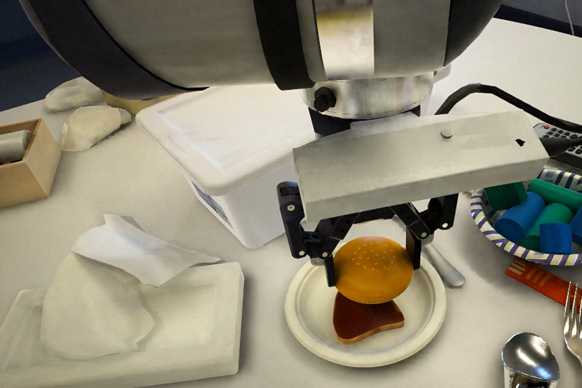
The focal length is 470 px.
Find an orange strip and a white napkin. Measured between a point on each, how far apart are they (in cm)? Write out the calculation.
Orange strip: pixel (523, 268), depth ≈ 46.7 cm
White napkin: pixel (79, 310), depth ≈ 44.2 cm
Difference in the image plane ≈ 43.0 cm
Depth difference = 46.7 - 44.2 = 2.5 cm
Distance = √(difference in the image plane² + depth difference²) = √(43.0² + 2.5²) = 43.1 cm
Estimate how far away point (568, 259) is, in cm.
43.1
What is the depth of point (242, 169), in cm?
43.9
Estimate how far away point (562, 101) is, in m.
0.704
